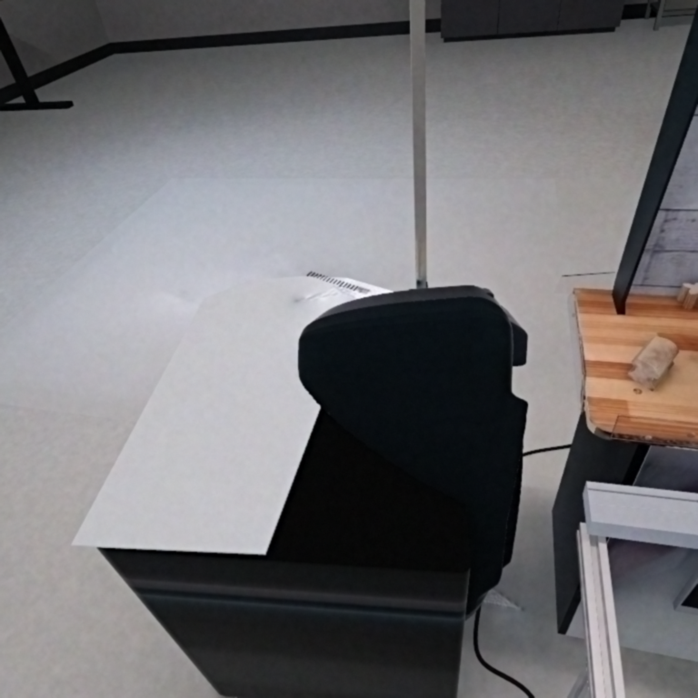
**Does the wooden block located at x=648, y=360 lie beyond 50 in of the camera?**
No

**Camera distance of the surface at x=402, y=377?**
22 in

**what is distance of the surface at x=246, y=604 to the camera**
24 in

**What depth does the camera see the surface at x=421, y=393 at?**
21 in

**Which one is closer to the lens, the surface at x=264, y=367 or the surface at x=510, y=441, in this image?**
The surface at x=510, y=441

